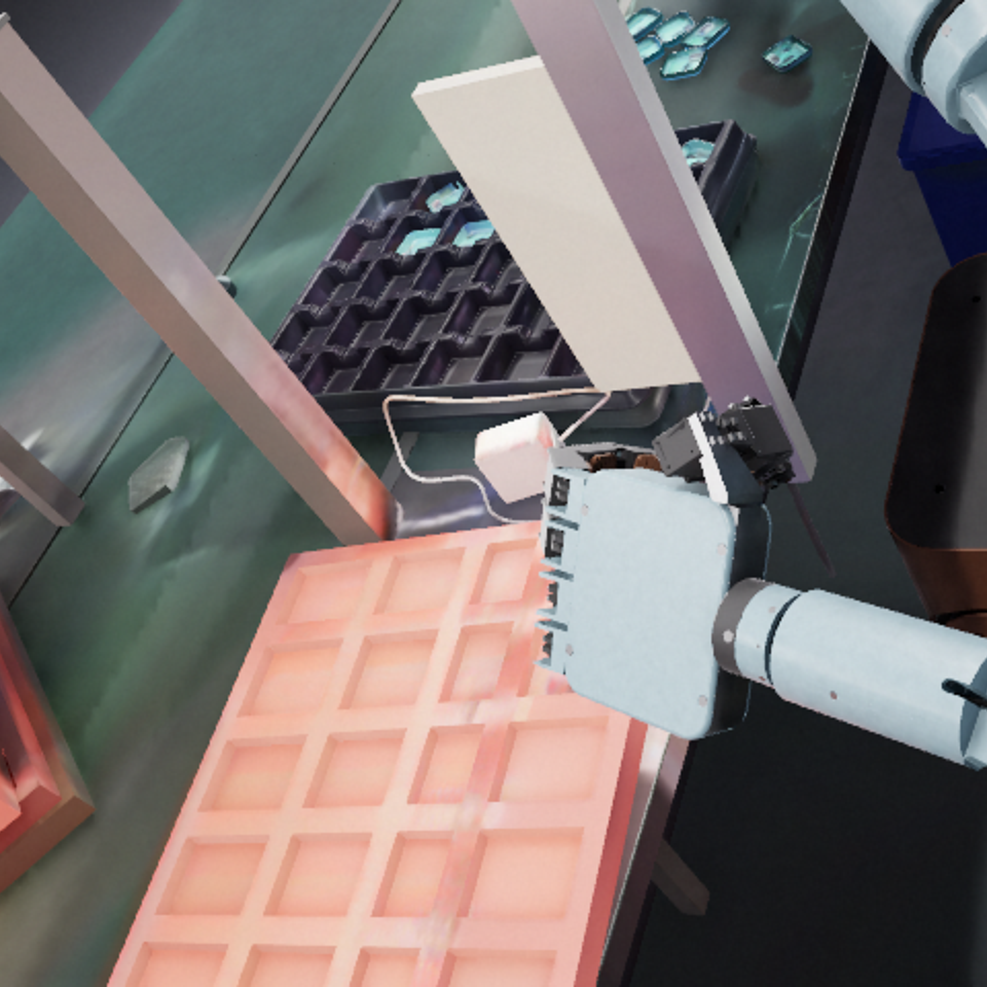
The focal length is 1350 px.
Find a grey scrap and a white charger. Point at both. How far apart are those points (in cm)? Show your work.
Grey scrap: at (157, 482), depth ≈ 123.1 cm
White charger: at (515, 467), depth ≈ 99.5 cm
Gap in the image plane ≈ 34.9 cm
Depth gap = 123.1 − 99.5 = 23.6 cm
Straight-line distance = √(gap in the image plane² + depth gap²) = √(34.9² + 23.6²) = 42.1 cm
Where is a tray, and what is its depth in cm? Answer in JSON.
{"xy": [77, 800], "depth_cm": 98.3}
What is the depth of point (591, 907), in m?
0.746
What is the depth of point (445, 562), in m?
0.992
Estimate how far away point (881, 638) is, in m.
0.519
